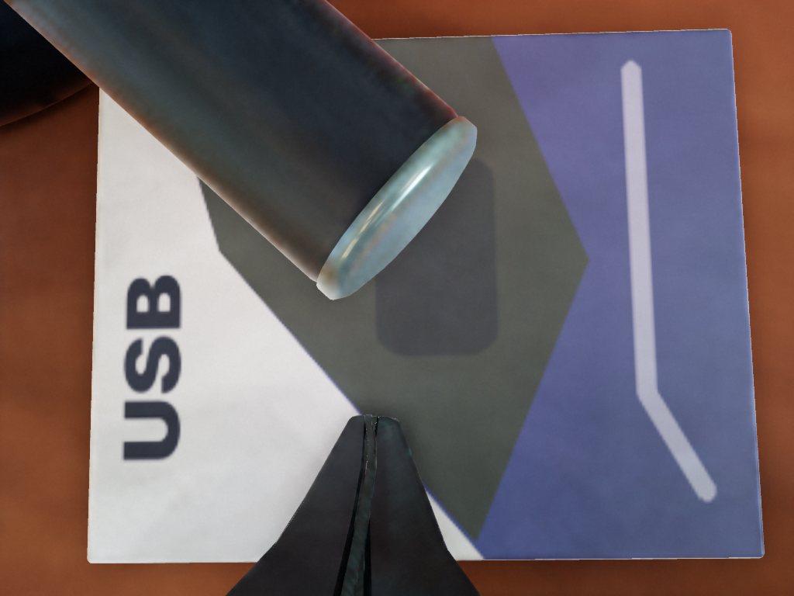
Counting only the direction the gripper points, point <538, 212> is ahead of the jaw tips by 37 mm.
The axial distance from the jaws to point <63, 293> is 64 mm.
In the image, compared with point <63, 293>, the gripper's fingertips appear lower.
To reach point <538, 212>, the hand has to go right.
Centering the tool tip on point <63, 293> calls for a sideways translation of 73 mm to the left.
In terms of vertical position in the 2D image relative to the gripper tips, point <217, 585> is further down.
